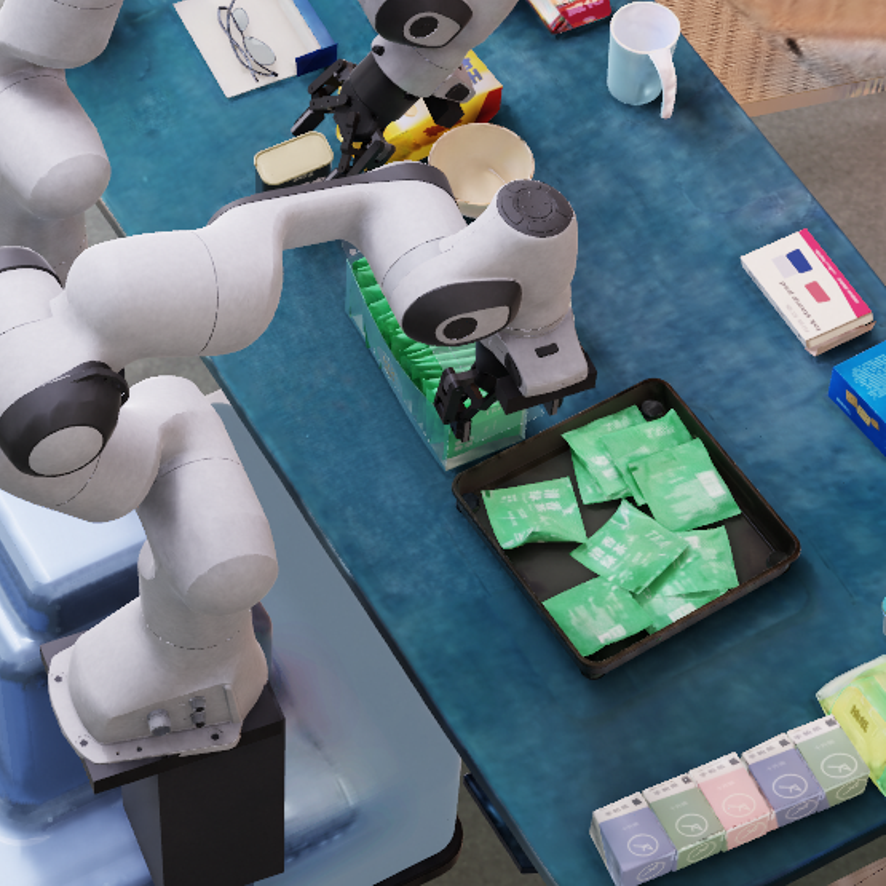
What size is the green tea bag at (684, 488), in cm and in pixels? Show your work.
True span ≈ 9.3 cm
Endpoints: (665, 450), (703, 524)
Apparent span = sqrt((703 - 665)^2 + (524 - 450)^2) = 83 px
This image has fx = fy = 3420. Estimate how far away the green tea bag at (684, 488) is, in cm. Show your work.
Depth = focal length * true span / apparent span = 3420 * 9.3 / 83 = 383.2 cm
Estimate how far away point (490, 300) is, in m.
3.05
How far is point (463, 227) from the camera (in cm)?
309.4
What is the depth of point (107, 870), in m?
3.79
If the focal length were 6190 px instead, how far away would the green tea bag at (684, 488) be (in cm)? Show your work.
Depth = focal length * true span / apparent span = 6190 * 9.3 / 83 = 693.6 cm
